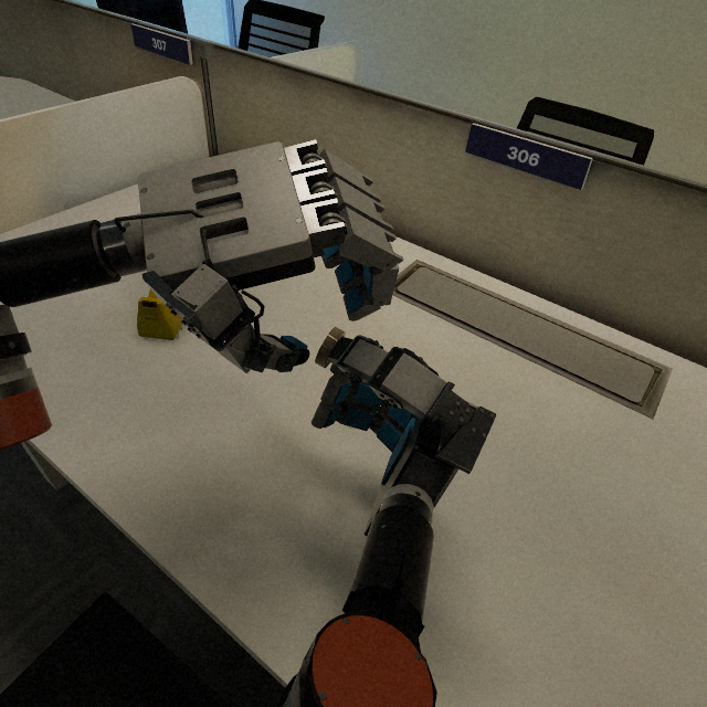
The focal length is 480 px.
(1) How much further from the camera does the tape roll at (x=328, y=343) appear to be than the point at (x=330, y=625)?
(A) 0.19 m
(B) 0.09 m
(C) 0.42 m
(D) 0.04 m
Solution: A
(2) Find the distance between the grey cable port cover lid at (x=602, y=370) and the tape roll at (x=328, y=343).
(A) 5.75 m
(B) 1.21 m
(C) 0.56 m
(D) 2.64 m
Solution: C
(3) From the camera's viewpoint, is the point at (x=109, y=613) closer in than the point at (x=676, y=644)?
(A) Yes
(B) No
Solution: B
